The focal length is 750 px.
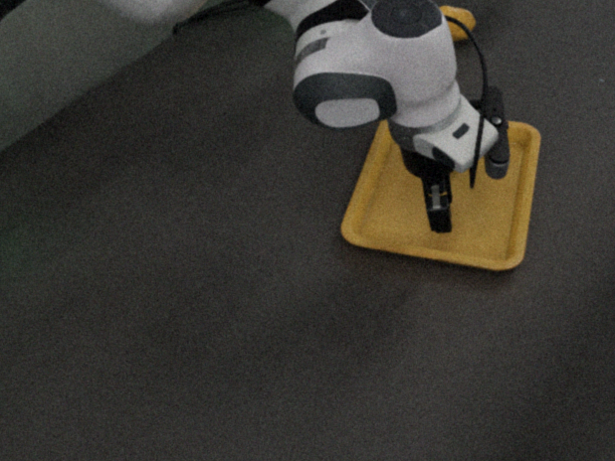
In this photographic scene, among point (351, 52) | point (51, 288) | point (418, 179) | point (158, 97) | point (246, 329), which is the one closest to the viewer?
point (351, 52)

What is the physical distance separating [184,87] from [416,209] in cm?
54.5

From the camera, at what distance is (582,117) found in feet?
4.237

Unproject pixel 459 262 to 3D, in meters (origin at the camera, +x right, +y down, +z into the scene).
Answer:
(0.211, 0.045, 1.037)

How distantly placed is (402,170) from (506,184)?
0.166 m

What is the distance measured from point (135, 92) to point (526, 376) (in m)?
0.896

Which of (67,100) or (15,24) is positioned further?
(67,100)

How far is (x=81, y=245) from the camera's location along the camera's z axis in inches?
45.28

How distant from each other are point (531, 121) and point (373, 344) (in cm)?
54.7

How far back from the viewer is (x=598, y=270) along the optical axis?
105.2 centimetres

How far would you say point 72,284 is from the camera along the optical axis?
3.596 ft

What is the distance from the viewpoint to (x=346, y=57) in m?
0.770

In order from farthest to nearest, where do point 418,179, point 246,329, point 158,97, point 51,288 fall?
1. point 158,97
2. point 418,179
3. point 51,288
4. point 246,329

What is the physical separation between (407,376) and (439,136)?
1.035 feet

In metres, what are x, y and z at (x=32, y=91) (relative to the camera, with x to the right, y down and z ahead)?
(-0.500, -0.252, 1.353)

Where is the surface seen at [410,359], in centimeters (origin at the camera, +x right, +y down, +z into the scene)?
(13.4, 16.7, 97.0)

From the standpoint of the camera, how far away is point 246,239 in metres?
1.137

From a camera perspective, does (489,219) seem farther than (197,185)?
No

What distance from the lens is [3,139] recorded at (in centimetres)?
134.3

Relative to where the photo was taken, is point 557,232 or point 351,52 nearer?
point 351,52

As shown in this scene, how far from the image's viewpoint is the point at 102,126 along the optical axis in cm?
135.8

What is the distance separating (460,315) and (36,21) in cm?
88.3

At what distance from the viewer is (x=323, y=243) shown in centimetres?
112.1
